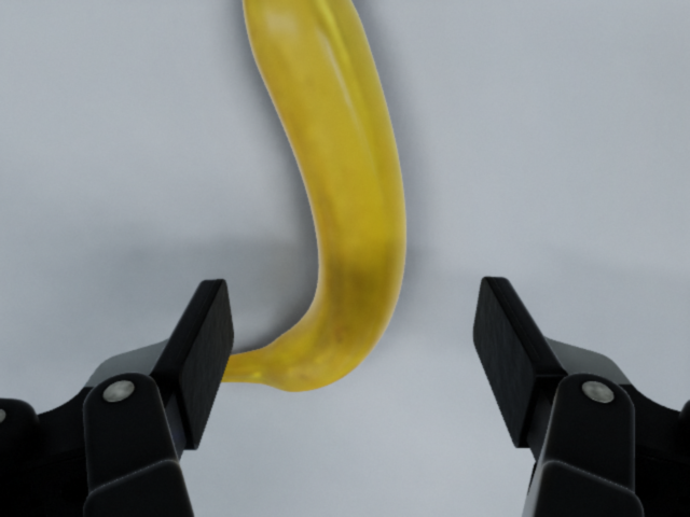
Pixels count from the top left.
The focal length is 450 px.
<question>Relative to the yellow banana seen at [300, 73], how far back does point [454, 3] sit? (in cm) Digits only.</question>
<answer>2.1</answer>
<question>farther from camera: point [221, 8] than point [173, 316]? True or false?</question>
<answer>False.</answer>
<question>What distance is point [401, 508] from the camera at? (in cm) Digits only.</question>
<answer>28.7</answer>
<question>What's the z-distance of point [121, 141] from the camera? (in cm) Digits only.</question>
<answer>17.7</answer>
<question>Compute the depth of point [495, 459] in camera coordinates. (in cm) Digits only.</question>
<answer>26.3</answer>
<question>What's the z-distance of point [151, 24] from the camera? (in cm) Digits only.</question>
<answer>15.7</answer>
